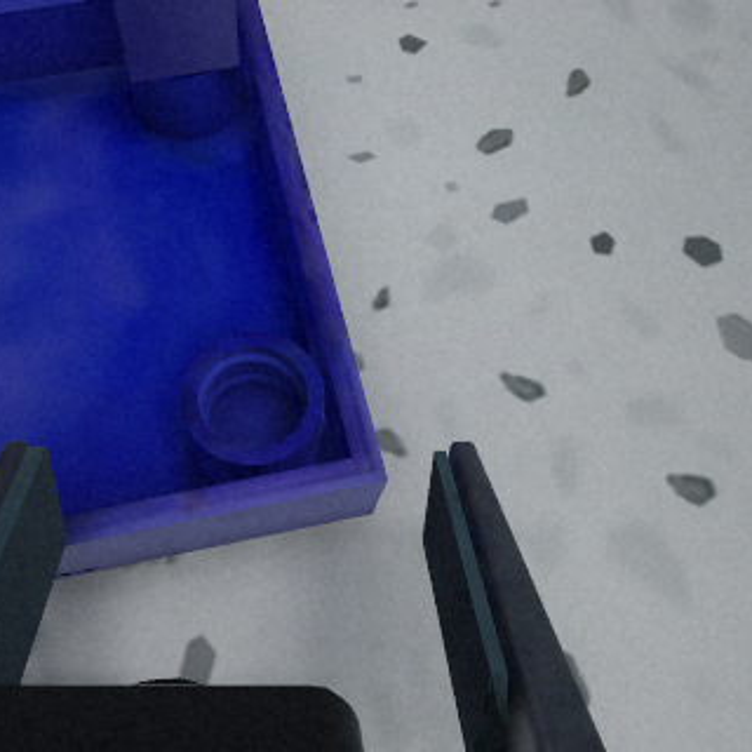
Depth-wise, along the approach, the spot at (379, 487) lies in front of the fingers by 31 millimeters.
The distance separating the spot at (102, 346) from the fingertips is 90 millimeters.
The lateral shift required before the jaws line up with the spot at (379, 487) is 28 millimeters right.
